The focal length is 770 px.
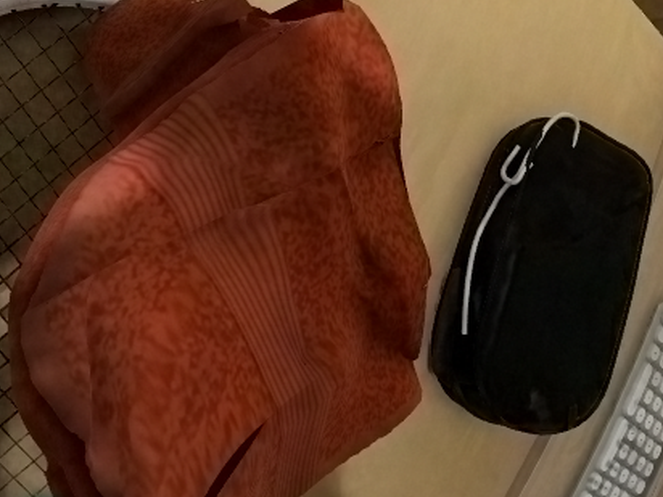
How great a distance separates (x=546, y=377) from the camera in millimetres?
529

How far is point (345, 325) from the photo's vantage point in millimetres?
265

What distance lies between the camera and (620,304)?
56.4 centimetres

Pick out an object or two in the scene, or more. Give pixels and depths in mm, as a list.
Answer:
- orange towel [263, 139]: 236 mm
- black pouch [510, 359]: 515 mm

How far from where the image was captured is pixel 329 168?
0.246m

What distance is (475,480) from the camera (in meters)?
0.584

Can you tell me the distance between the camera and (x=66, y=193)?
0.707 feet

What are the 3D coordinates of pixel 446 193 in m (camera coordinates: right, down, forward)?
(0.082, -0.037, 0.545)

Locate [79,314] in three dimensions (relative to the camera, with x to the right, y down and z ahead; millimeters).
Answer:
(-61, 17, 182)

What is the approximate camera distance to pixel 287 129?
0.238 meters

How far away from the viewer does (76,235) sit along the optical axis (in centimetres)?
19.9

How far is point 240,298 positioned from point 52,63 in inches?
9.90
